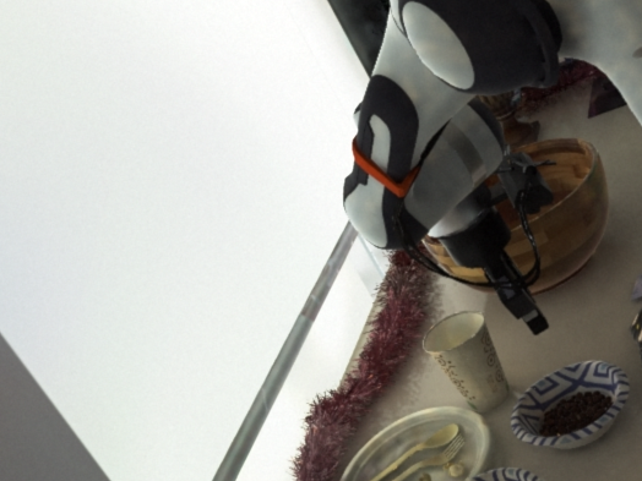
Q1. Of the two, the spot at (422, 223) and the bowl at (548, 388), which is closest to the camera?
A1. spot at (422, 223)

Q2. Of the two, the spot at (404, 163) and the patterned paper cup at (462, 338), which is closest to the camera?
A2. spot at (404, 163)

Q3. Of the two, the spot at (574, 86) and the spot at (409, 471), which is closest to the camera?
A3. spot at (409, 471)

